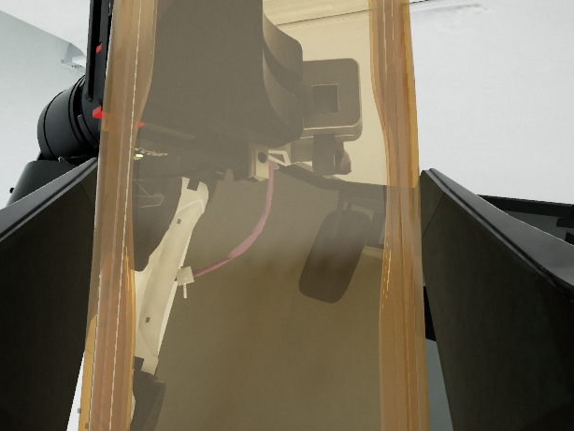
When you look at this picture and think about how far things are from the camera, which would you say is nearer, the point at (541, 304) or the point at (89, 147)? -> the point at (541, 304)
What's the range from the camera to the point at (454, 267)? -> 11.7 centimetres
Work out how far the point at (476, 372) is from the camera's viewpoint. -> 10.8 centimetres
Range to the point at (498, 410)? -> 9.9 centimetres
